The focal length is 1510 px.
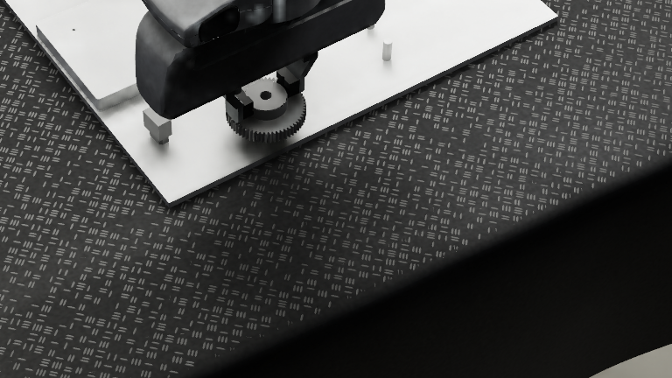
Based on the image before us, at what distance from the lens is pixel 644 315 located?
134.6 centimetres

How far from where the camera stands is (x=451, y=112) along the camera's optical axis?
1214mm

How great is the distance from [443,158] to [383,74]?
9.7 centimetres

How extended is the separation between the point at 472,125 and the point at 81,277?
13.17 inches

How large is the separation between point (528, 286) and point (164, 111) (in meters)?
0.327

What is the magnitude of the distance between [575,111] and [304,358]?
31.3 cm

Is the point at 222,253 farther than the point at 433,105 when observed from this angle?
No

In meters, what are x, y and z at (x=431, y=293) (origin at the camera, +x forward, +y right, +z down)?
(1.122, 0.071, 0.078)

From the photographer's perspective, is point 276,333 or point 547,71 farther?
point 547,71

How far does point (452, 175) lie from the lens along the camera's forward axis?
1.170m

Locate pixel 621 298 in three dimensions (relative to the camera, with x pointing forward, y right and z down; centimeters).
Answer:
(130.1, 24.7, 9.5)

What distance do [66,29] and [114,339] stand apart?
0.303 meters

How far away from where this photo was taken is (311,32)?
1.111 m

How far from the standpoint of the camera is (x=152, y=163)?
1.158m

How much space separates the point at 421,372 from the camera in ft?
3.891

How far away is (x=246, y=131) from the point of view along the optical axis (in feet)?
3.762

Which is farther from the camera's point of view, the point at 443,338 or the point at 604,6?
the point at 604,6

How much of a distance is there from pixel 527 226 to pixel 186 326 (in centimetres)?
27.0

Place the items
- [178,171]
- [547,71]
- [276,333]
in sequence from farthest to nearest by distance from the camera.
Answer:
[547,71] > [178,171] > [276,333]

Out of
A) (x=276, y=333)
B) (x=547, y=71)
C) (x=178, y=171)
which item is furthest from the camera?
(x=547, y=71)

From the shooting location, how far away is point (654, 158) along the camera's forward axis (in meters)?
1.188

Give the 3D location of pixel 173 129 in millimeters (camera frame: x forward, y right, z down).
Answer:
(1182, -127, -46)

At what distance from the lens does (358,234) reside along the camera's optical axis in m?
1.128
